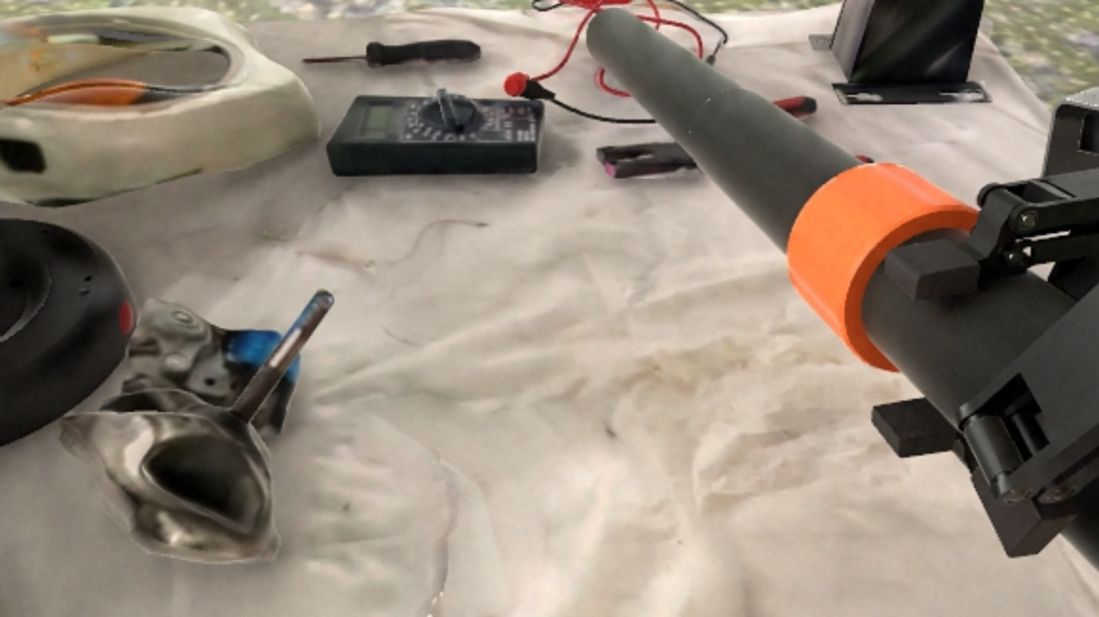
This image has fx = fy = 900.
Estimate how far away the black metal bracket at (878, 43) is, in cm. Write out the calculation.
Physical size: about 12.5 cm
Opposite edges: (810, 43), (975, 43)
Apparent size = 975 - 810 = 165 px
Distance from the camera = focal length * physical size / apparent size = 900 * 12.5 / 165 = 68.2 cm
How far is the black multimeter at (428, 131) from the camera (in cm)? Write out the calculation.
Physical size: about 13.7 cm
Opposite edges: (332, 133), (544, 130)
Apparent size = sqrt((544 - 332)^2 + (133 - 130)^2) = 212 px
Distance from the camera = focal length * physical size / apparent size = 900 * 13.7 / 212 = 58.2 cm
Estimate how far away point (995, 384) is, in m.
0.156
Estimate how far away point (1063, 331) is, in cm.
14.4
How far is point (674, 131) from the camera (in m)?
0.466
